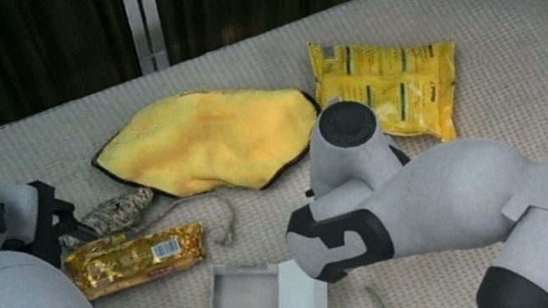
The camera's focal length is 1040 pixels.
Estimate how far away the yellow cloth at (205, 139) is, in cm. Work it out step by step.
Actual size ≈ 14.9 cm
Endpoints: (201, 89), (210, 190)
Size in the image = √((210 - 201)² + (190 - 89)²) = 101 px
Depth = focal length · actual size / size in the image = 1040 · 14.9 / 101 = 153.4 cm
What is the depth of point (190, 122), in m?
1.549
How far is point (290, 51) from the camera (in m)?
1.666
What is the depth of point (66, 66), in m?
1.858
